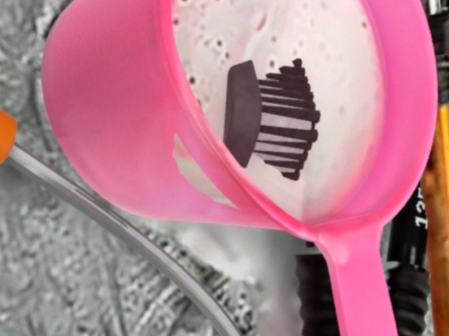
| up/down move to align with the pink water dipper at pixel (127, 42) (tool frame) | Down by 5.1 cm |
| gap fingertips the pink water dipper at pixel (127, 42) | 20.0 cm |
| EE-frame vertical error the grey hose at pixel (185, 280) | Down by 17.9 cm |
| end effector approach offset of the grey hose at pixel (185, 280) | 20.7 cm |
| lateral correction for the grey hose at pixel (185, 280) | Right by 2.5 cm |
